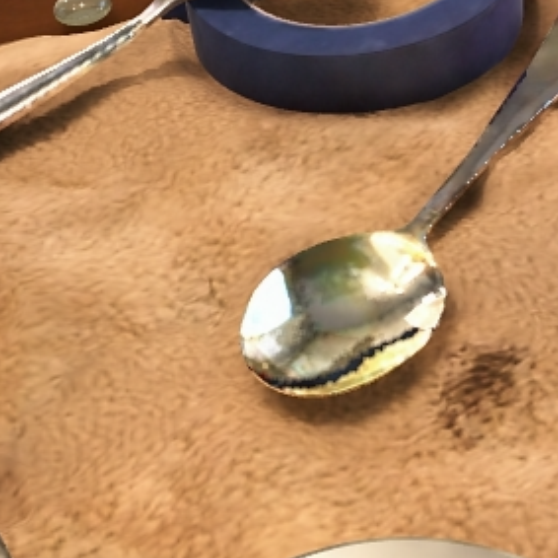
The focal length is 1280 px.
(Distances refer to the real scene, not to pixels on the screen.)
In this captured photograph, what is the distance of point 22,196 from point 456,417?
0.479 feet

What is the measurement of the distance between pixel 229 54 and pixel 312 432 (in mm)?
136

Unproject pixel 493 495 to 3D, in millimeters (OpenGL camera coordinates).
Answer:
(47, -47, -276)

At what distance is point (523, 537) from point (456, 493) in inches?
0.70

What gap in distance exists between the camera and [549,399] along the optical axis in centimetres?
29.6

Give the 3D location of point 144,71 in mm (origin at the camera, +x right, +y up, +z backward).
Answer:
(-41, 64, -401)

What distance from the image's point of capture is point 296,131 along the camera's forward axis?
36.8cm

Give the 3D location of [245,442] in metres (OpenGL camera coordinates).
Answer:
(-0.008, -0.037, -0.294)

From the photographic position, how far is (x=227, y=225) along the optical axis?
1.134 ft

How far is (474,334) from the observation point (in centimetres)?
31.3

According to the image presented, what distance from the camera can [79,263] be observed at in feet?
1.129

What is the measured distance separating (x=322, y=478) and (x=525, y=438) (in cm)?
4.7

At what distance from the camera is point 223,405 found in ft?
0.996

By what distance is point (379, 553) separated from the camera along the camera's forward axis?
9.6cm

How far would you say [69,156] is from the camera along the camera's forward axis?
0.379 metres

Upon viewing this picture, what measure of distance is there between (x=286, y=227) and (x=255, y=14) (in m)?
0.078

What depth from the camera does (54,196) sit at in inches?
14.47
